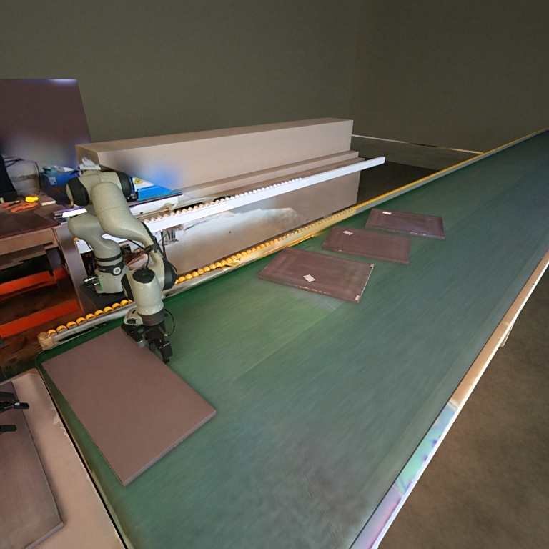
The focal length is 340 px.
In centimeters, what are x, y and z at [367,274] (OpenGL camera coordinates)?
(49.3, 0.2, -180.9)

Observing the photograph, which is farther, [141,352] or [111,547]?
[141,352]

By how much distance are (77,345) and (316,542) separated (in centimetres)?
107.9

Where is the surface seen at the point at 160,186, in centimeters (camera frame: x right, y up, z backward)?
(-96.2, 73.9, -289.1)

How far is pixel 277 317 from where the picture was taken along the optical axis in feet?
4.95

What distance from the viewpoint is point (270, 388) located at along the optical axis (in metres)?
1.17

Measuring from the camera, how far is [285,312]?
154.4 centimetres

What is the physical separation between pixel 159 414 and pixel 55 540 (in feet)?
1.16

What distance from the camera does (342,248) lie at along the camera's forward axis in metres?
2.08

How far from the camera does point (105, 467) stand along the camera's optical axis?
0.93 metres

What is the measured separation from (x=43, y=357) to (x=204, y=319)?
2.005ft

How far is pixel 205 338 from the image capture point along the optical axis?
1.38 meters

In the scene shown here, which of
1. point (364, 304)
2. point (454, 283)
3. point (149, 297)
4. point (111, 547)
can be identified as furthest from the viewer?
point (454, 283)

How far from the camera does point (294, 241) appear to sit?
7.223 ft

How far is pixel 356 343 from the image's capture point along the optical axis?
1369mm

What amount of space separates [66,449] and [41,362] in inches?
15.93

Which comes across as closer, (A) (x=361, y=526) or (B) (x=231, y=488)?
(A) (x=361, y=526)
